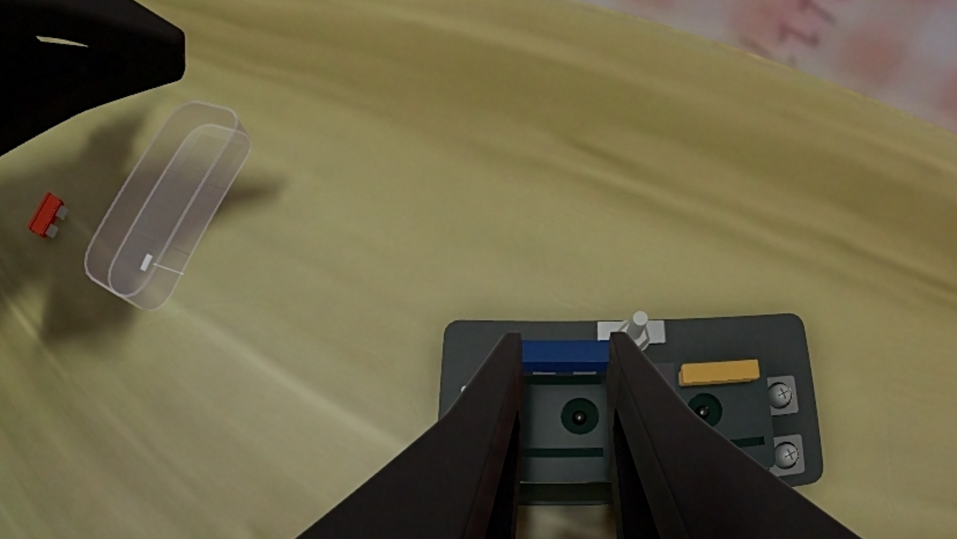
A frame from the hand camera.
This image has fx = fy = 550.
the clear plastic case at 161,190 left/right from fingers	left 14.9 cm
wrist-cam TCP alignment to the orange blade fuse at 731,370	right 3.8 cm / down 1.4 cm
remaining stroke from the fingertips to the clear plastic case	7.3 cm
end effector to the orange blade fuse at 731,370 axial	0.7 cm
